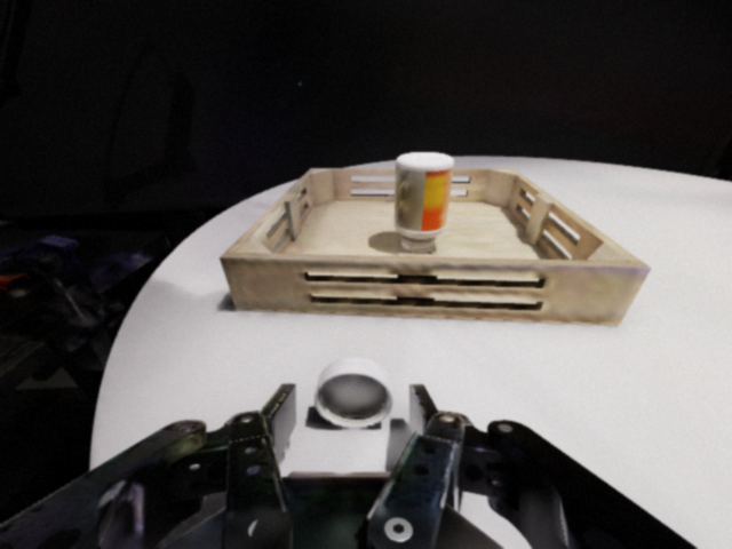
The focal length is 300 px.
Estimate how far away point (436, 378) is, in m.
0.19
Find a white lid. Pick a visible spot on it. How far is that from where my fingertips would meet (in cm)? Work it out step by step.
Where the fingertips would meet: pixel (353, 400), depth ≈ 15.6 cm
White lid: pixel (352, 381), depth ≈ 15.8 cm
Forward = object depth - fingertip depth = 15.8 - 15.6 = 0.2 cm
Right of the fingertips ≈ 0.0 cm
Down from the fingertips ≈ -0.9 cm
Distance = sqrt(forward^2 + right^2 + down^2) = sqrt(0.2^2 + 0.0^2 + (-0.9)^2) = 0.9 cm
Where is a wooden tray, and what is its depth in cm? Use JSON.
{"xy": [340, 252], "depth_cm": 32.8}
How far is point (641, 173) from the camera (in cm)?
58.2
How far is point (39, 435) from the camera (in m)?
1.29
